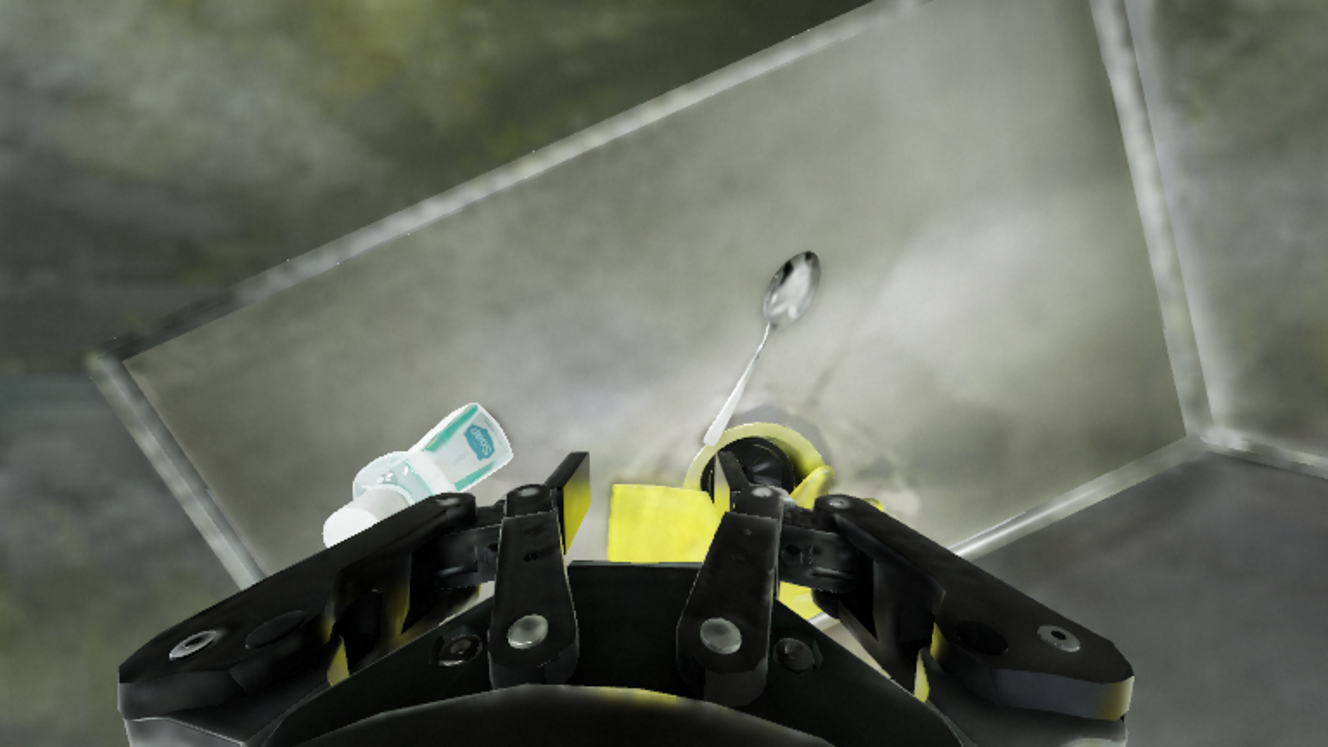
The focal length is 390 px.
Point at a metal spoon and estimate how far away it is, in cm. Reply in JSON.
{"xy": [794, 294], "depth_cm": 27.1}
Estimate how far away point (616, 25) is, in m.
0.172
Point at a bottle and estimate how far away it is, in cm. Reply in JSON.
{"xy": [422, 467], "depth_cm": 18.7}
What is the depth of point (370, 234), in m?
0.247
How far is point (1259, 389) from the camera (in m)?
0.275
